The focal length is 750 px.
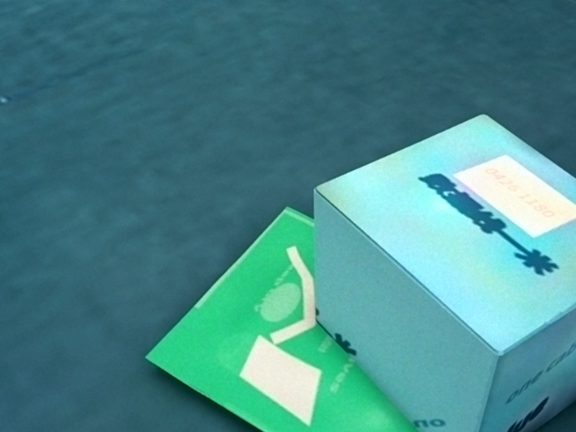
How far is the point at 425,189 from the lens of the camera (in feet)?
0.730

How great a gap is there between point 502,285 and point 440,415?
4.7 cm

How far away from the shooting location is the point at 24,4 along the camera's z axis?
45.5 centimetres

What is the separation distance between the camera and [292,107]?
1.215ft

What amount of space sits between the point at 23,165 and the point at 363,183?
0.627ft

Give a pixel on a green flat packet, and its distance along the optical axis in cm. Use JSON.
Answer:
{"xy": [324, 413], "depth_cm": 23.7}

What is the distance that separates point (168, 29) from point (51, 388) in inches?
9.28

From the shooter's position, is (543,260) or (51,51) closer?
(543,260)

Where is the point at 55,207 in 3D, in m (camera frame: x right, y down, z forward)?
(-0.100, -0.003, 0.327)

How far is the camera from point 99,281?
0.295m

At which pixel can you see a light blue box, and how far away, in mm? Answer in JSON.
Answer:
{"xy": [545, 314], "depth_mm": 190}

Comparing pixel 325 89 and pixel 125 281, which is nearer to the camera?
pixel 125 281

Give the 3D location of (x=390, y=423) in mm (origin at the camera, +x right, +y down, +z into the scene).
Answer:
(33, 66, 235)

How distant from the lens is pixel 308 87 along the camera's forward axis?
38.1cm

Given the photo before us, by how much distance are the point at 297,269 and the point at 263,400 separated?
0.192ft

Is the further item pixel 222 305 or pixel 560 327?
pixel 222 305

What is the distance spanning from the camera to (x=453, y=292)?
193 millimetres

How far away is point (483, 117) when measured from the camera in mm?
251

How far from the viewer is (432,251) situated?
20.4 centimetres
